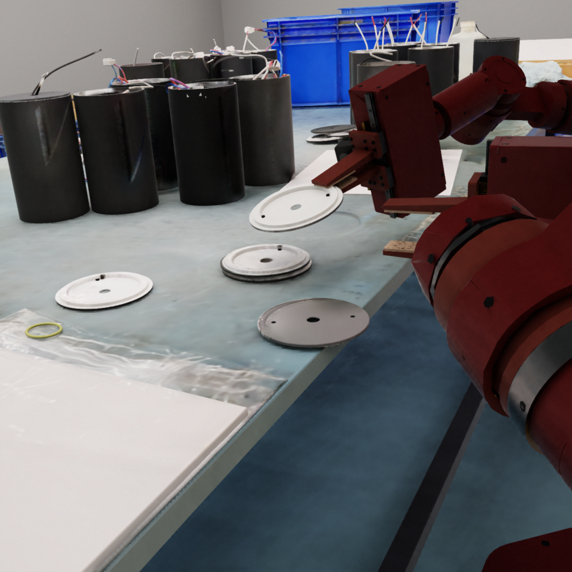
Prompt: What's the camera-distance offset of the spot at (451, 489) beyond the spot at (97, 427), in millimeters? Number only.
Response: 1188

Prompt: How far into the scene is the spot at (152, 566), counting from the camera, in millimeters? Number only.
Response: 1458

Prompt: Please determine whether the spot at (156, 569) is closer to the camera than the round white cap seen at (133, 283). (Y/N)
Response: N

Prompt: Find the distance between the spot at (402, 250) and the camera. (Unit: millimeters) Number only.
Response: 560

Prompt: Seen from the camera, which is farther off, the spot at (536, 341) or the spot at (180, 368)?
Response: spot at (180, 368)

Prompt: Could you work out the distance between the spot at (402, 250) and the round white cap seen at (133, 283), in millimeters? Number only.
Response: 285

